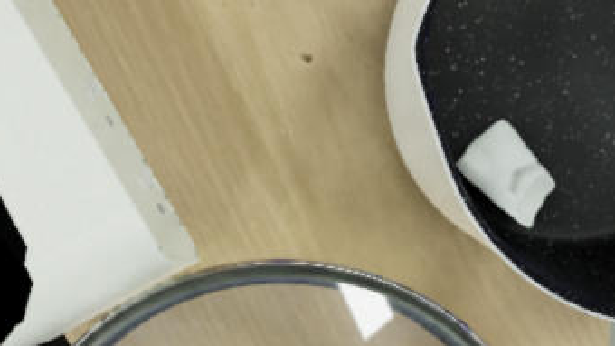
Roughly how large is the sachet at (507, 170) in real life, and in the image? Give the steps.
True span ≈ 3.8 cm
Edge pixels: (476, 139), (541, 204)
Apparent span = √((541 - 476)² + (204 - 139)²) = 92 px
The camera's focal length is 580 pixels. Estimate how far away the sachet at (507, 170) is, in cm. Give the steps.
Distance = focal length · true span / apparent span = 580 · 3.8 / 92 = 24.0 cm
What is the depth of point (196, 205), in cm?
25.3
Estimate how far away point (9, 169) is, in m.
0.19
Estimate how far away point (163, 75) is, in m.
0.24
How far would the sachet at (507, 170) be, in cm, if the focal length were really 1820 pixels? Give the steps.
Distance = focal length · true span / apparent span = 1820 · 3.8 / 92 = 75.2 cm
